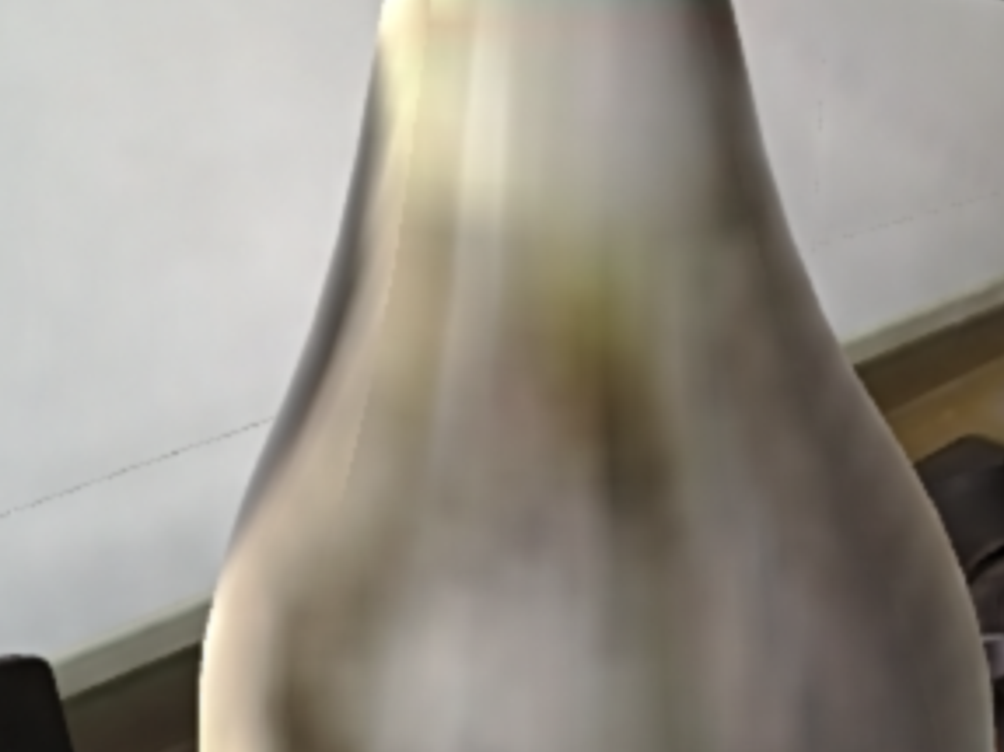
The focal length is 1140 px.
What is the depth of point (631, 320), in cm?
8.2
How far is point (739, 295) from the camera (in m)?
0.09
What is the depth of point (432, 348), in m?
0.08
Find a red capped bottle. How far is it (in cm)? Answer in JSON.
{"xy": [617, 669], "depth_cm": 8.2}
